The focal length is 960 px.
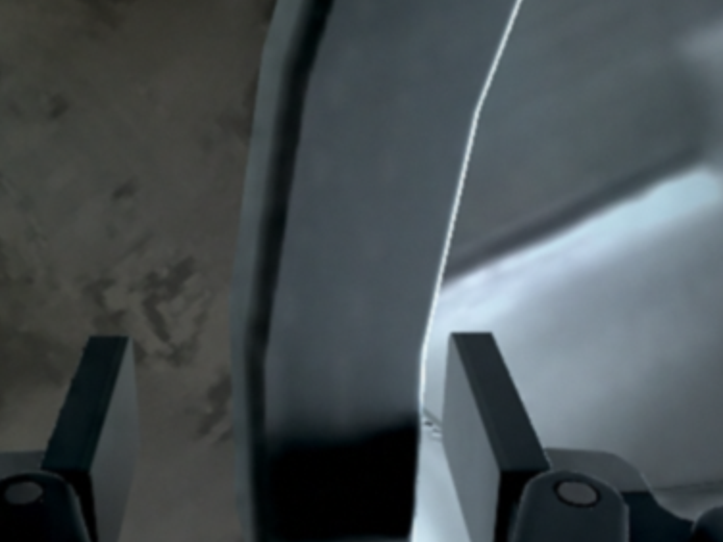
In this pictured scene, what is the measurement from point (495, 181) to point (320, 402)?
0.243 metres

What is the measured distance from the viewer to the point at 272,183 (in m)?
0.118

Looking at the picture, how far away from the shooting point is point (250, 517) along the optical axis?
13.8 centimetres

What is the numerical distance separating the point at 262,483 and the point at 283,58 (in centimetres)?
5.7

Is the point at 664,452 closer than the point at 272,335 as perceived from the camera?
No

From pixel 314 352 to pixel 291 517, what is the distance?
1.03 inches

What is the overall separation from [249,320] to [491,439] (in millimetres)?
35

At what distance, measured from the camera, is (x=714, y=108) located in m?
0.371

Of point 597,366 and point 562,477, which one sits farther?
point 597,366

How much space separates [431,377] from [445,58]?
281mm

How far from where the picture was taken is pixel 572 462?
5.07 inches

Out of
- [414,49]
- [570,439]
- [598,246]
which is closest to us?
[414,49]

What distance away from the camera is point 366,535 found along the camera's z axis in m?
0.139

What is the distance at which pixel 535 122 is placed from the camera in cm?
35.4

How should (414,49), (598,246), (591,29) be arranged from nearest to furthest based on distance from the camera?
1. (414,49)
2. (591,29)
3. (598,246)

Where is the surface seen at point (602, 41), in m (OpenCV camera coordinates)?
(0.084, -0.081, 0.348)

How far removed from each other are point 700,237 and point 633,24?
94 mm

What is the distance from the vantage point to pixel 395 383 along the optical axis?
5.11 inches

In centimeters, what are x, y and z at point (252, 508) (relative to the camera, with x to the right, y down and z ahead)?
(-1.5, 3.4, 13.5)

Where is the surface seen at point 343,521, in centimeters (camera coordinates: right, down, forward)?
(-0.3, 3.6, 13.7)

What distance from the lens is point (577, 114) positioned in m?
0.357

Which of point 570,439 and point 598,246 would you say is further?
point 570,439

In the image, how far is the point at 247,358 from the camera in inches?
4.98
